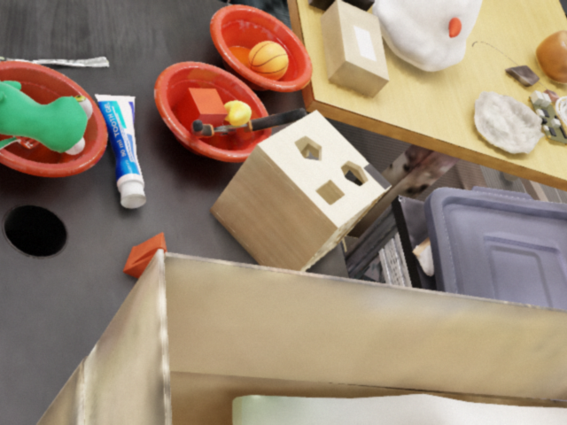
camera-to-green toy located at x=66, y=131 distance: 1.054 metres
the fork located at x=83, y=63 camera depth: 1.242 metres
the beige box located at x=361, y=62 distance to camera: 1.461 metres
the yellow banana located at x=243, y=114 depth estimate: 1.223 metres
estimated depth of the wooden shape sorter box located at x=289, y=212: 1.118 metres
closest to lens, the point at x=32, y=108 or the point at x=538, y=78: the point at x=32, y=108
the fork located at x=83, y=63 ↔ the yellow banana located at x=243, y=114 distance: 0.230 metres
